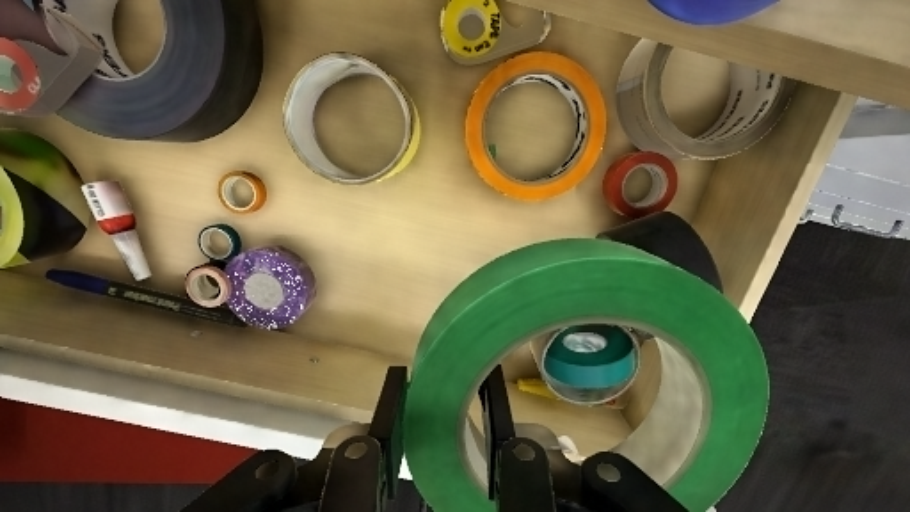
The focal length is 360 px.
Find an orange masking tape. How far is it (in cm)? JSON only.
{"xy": [496, 82], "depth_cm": 26.3}
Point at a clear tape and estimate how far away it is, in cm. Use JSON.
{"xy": [761, 112], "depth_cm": 24.8}
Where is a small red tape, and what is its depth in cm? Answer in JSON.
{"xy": [622, 207], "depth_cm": 29.0}
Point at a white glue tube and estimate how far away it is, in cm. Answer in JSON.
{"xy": [112, 196], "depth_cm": 29.2}
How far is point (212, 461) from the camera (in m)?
1.249
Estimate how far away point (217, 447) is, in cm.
123.4
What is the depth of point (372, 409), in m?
0.271
